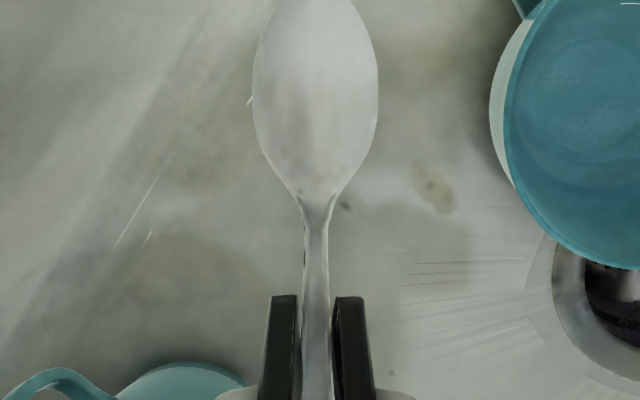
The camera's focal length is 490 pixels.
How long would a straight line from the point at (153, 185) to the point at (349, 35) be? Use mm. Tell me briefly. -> 112 mm
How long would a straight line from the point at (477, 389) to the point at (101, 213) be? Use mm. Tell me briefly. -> 181 mm
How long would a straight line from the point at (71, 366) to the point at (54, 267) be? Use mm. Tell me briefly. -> 63 mm
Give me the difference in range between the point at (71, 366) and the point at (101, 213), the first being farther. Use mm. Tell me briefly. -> Something like 34 mm.
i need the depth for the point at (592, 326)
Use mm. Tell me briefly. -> Roughly 215 mm from the viewpoint.
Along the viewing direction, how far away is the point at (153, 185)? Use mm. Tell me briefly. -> Roughly 195 mm from the viewpoint.
